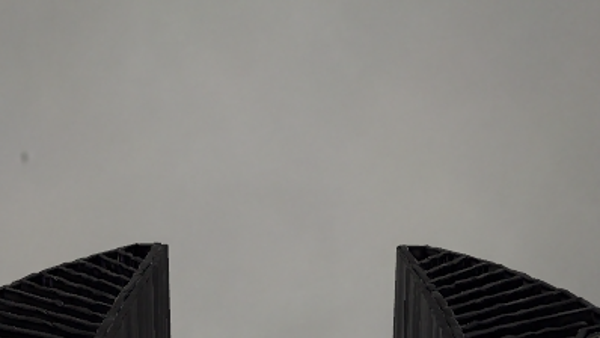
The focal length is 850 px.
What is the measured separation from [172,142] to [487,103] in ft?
0.396

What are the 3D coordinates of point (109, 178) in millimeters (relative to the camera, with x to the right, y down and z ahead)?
(-74, 4, 329)

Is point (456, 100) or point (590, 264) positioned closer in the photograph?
point (590, 264)

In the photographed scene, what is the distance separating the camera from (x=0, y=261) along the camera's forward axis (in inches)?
12.47

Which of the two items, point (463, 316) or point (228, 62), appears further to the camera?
point (228, 62)

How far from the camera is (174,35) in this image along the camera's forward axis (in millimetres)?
376

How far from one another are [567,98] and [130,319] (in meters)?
0.212

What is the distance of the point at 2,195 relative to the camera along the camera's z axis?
13.37 inches

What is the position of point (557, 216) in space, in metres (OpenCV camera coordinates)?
(0.080, 0.015, 0.267)

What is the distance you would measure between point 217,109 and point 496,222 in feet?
0.404

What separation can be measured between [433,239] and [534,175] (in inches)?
1.56

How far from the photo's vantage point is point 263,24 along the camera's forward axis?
0.364 meters

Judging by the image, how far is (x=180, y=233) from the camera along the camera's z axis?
0.303 m

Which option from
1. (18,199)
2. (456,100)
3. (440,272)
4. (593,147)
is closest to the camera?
(440,272)

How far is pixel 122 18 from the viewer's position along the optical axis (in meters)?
0.394

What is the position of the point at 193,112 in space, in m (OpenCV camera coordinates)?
(-0.042, -0.023, 0.341)

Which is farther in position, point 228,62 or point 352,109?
point 228,62

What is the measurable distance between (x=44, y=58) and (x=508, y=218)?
229mm

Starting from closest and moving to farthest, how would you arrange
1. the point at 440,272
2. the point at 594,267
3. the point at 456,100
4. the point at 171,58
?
the point at 440,272 → the point at 594,267 → the point at 456,100 → the point at 171,58

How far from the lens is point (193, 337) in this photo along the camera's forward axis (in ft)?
0.896

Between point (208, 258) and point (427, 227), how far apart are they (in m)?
0.075

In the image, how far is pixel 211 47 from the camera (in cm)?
36.4

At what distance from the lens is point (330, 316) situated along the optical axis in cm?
26.5
